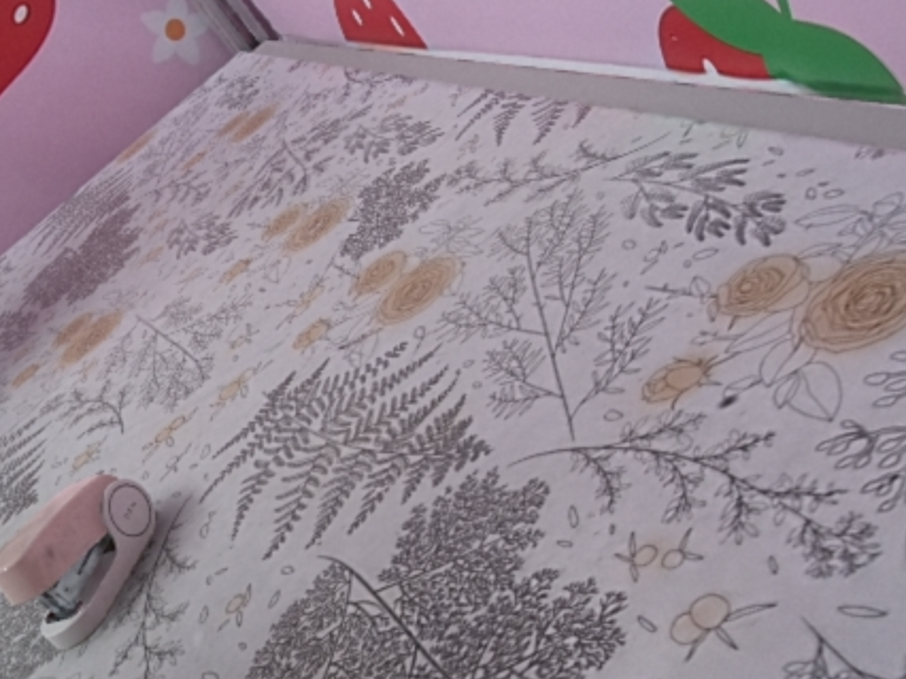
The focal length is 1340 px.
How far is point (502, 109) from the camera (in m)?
0.63
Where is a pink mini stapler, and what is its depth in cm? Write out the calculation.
Position in the image: (88, 516)
Edges: (38, 600), (146, 491)
Span in the image = sqrt((146 - 38)**2 + (600 - 491)**2) = 153 px
Real span ~ 5.8 cm
Distance = focal length * real span / span in the image = 1340 * 5.8 / 153 = 50.8 cm
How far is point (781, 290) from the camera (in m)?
0.38
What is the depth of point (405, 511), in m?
0.42
